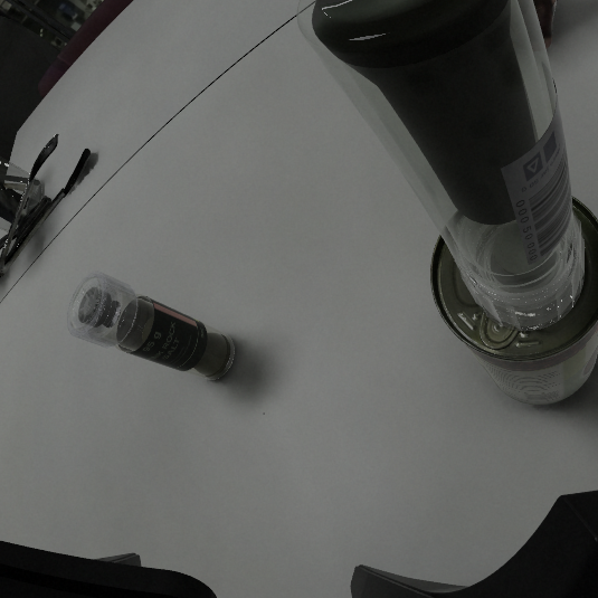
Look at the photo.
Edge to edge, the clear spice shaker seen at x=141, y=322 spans 4 centimeters.
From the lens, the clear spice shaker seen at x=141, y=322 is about 31 centimeters away.
